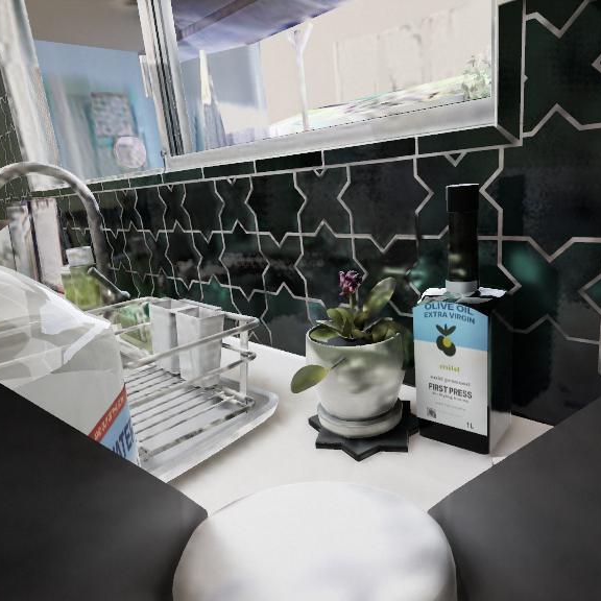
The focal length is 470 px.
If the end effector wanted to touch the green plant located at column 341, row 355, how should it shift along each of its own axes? 24 millimetres right; 86 millimetres down; 398 millimetres forward
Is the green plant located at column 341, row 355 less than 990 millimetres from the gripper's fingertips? Yes
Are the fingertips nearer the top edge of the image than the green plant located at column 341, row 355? No
